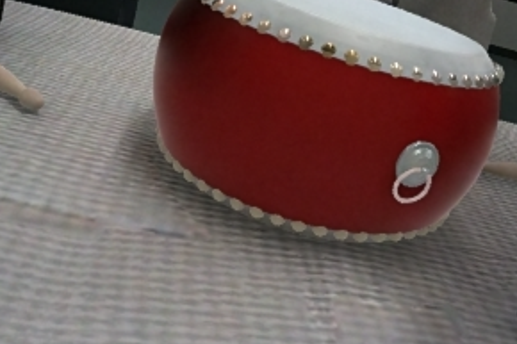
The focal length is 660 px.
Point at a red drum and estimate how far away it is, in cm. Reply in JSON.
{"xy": [357, 152], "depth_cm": 36.4}
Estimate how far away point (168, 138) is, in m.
0.415
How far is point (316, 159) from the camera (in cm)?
36.4
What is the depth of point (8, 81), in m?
0.459
